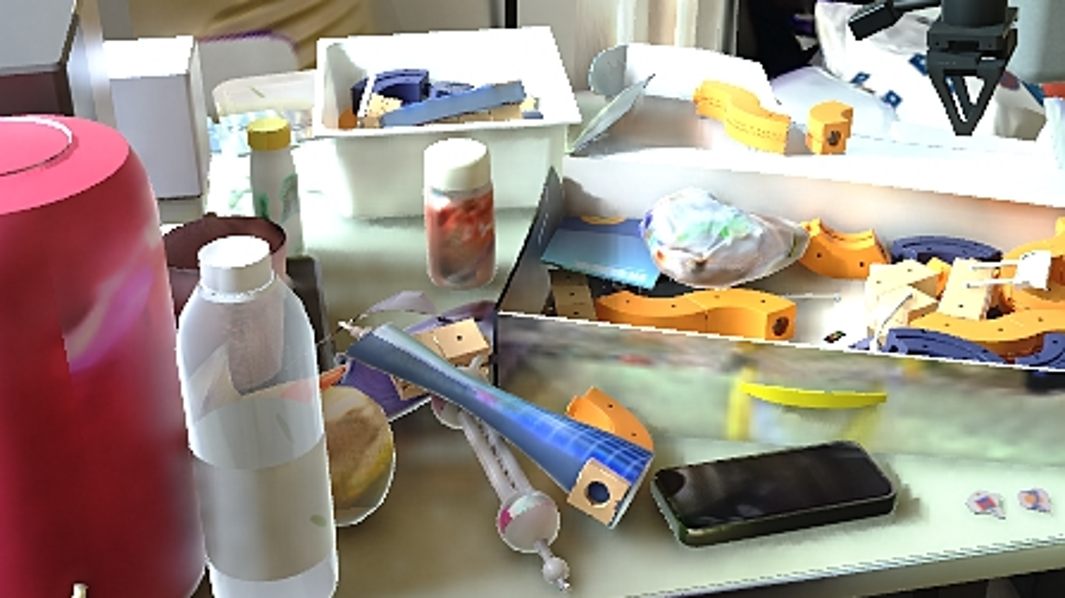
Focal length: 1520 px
The jar seen at (451,215) has a width of 0.063 m.
Depth-wise, of the jar seen at (451,215) and the blue tapered tube seen at (613,461), the nearer is the blue tapered tube.
The estimated distance from the phone seen at (785,489) to the tall clear bottle seen at (251,456) is 0.395 m.
Checking the tall clear bottle seen at (251,456) against the phone seen at (785,489), the farther from the camera turns out to be the phone.
